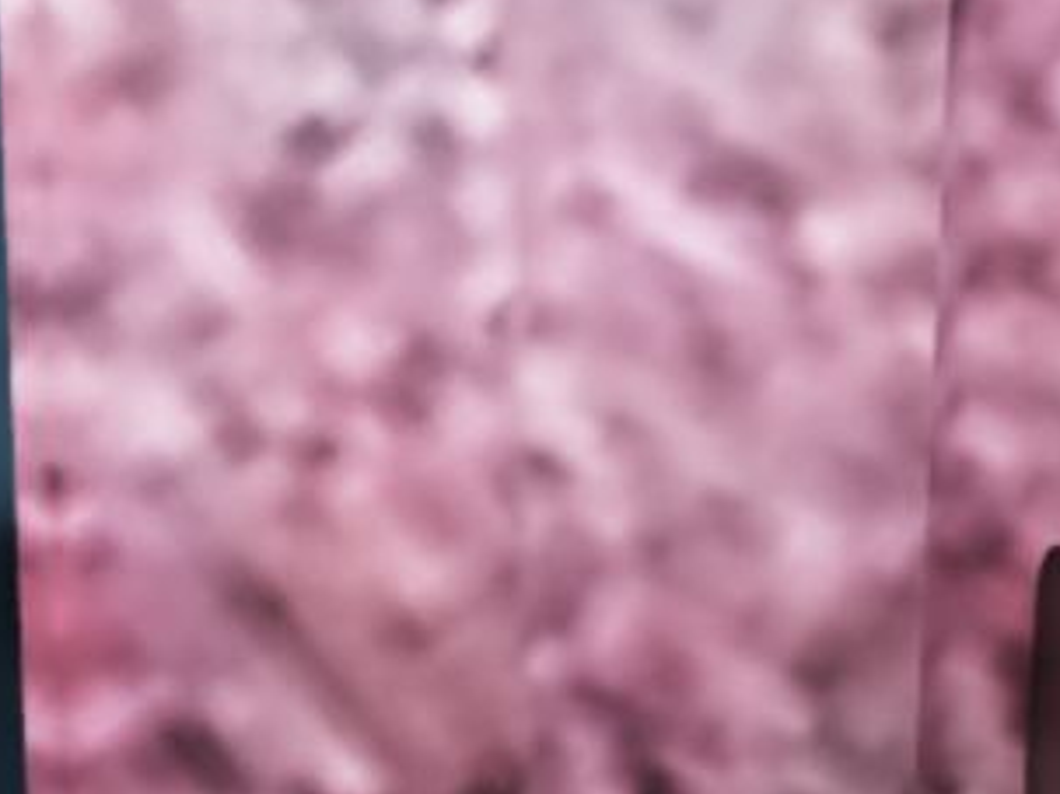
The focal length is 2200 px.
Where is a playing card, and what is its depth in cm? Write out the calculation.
Pixel: (390, 236)
Edge pixels: (11, 318), (936, 318)
Apparent size = 936 − 11 = 925 px
True size ≈ 5.7 cm
Distance = focal length × true size ÷ apparent size = 2200 × 5.7 ÷ 925 = 13.6 cm
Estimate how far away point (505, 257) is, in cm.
13.5
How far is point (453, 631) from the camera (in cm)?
14.0
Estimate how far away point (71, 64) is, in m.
0.133
